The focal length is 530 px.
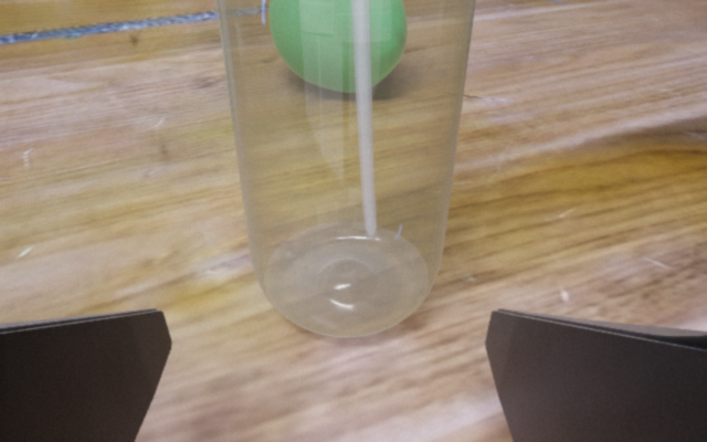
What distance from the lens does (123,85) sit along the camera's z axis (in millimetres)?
299

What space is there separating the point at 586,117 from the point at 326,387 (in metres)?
0.204

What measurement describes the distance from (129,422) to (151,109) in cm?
20.6

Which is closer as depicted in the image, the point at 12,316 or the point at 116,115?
the point at 12,316

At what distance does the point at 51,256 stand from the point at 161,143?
0.267 feet

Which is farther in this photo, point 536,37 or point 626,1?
point 626,1

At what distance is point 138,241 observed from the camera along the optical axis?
0.192 meters

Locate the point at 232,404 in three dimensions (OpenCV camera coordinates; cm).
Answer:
(-3.2, 4.8, 14.0)

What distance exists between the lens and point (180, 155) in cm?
23.9

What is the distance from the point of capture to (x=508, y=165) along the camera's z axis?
0.235 meters

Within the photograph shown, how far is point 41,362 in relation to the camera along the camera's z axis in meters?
0.075

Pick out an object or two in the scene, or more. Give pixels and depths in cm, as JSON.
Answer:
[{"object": "clear spray bottle", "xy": [348, 98], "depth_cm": 10.4}]

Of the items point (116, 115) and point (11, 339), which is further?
point (116, 115)

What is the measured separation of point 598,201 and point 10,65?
1.098ft

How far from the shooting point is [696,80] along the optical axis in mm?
311

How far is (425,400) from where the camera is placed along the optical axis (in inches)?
5.55

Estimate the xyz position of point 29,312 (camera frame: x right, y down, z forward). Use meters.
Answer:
(-0.101, 0.028, 0.165)

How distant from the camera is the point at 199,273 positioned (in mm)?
179
